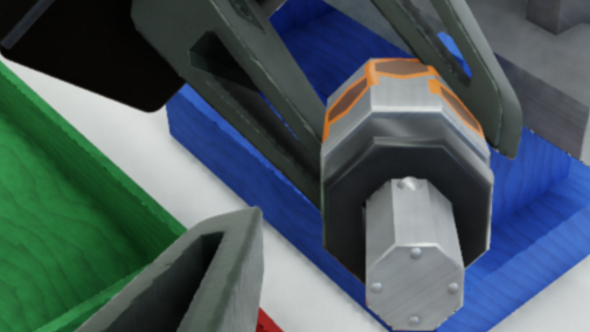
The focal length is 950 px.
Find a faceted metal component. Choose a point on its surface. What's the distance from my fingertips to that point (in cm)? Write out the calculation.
Where the fingertips would meet: at (431, 245), depth ≈ 12.1 cm
Faceted metal component: at (415, 209), depth ≈ 12.5 cm
Ahead = object depth − fingertip depth = 12.5 − 12.1 = 0.4 cm
Right of the fingertips ≈ -0.2 cm
Down from the fingertips ≈ -0.4 cm
Total distance = √(ahead² + right² + down²) = √(0.4² + (-0.2)² + (-0.4)²) = 0.6 cm
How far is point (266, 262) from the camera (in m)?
0.346
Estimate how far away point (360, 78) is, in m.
0.164
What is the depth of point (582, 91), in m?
0.245
